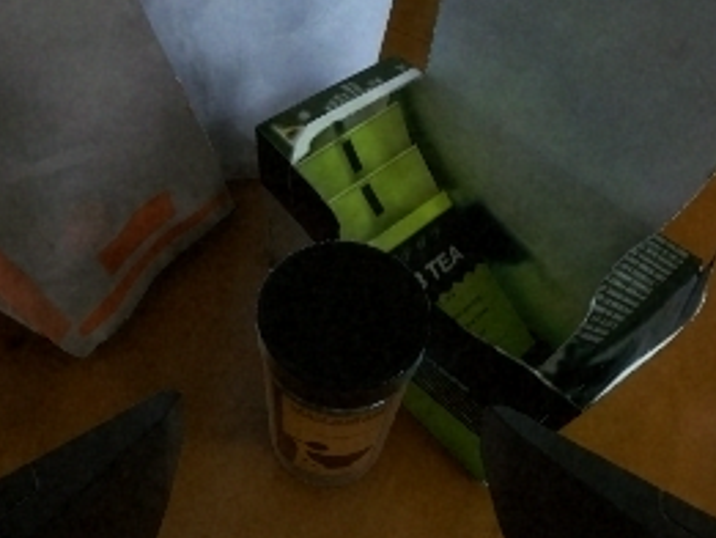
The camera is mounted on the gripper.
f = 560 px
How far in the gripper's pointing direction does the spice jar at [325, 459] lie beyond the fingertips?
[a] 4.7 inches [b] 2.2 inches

b

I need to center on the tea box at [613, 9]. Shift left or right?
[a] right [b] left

a

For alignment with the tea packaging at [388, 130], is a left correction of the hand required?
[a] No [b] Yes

a

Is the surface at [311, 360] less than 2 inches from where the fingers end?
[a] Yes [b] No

a

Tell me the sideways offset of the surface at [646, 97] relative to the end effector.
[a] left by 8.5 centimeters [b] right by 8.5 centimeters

b

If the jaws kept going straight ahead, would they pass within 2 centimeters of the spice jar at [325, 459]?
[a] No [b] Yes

a

